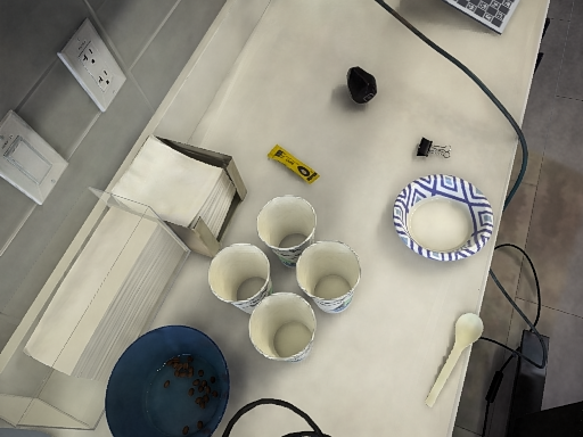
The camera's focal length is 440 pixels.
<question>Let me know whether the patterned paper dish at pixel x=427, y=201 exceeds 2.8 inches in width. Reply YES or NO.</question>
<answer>YES.</answer>
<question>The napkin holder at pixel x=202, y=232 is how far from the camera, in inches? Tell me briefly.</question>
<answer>Depth: 27.1 inches.</answer>
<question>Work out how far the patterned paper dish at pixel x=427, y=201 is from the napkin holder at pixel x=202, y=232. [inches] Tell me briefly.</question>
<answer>It's about 14.8 inches.</answer>
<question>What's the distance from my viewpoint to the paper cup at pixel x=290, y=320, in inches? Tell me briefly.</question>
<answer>Around 26.5 inches.</answer>
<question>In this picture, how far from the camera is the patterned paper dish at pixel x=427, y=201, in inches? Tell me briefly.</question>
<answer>The depth is 29.4 inches.</answer>
